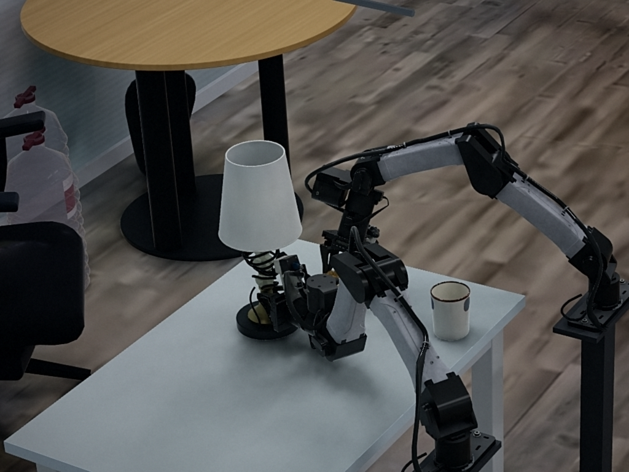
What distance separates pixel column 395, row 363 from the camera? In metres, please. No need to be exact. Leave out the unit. 3.6
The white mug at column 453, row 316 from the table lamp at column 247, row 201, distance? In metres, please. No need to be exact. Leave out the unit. 0.5
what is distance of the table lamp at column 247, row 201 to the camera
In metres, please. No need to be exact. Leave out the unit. 3.5
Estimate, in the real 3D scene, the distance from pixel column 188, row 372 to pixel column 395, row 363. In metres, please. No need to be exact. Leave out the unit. 0.4
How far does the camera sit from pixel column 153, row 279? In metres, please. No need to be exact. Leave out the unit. 5.5
